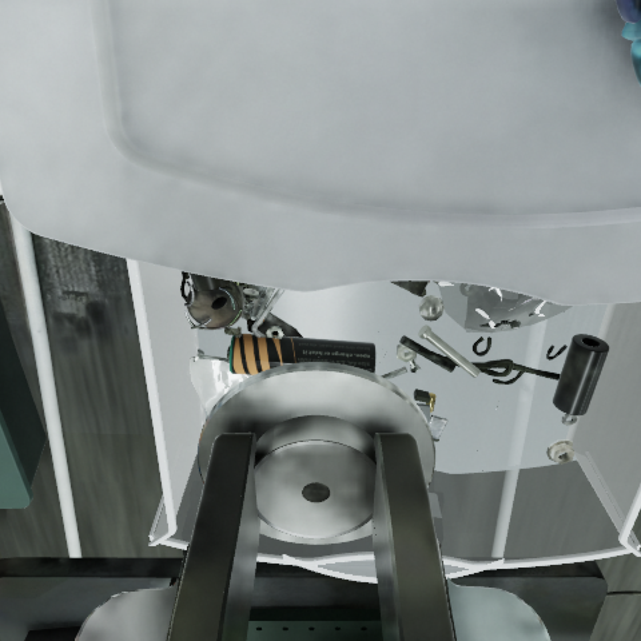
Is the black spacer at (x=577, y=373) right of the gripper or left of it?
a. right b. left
a

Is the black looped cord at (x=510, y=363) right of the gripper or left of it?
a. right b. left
a

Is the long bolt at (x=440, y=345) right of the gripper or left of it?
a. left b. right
b

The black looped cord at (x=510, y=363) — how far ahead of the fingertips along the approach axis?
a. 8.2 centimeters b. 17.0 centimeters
a

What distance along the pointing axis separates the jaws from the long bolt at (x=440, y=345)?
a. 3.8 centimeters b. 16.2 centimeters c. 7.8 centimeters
c

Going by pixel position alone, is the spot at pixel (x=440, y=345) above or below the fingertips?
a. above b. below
a

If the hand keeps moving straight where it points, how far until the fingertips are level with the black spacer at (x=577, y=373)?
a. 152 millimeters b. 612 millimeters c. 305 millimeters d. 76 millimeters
d

